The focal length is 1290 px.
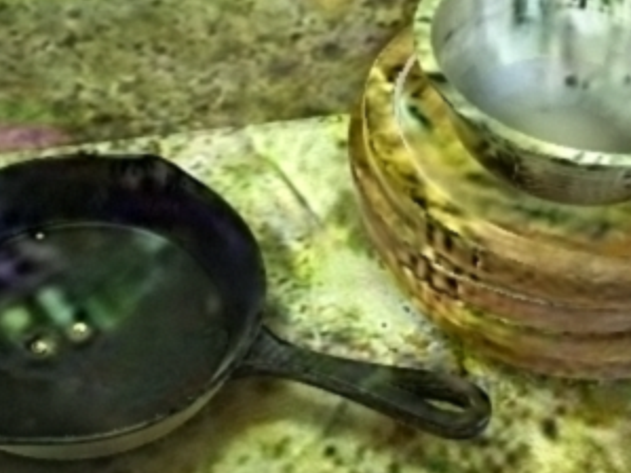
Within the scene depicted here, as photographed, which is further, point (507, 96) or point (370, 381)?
point (507, 96)

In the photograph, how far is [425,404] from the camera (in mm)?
498

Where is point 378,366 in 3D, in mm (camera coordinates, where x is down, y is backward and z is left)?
(52, -511, -25)

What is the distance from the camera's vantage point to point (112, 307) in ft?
1.845

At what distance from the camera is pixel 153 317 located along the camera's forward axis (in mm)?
559

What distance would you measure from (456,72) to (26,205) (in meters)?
0.204

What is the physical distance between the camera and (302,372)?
0.509 m

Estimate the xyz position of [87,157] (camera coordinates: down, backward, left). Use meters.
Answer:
(-0.036, -0.586, 0.103)

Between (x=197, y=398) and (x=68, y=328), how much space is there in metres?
0.087

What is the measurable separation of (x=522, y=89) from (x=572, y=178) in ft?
0.313

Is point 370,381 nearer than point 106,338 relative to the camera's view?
Yes

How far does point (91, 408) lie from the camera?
52.5 cm

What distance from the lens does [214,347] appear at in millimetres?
549

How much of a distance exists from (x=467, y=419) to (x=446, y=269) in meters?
0.060

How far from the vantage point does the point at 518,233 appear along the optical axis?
1.654 feet

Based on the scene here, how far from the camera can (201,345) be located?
550 mm
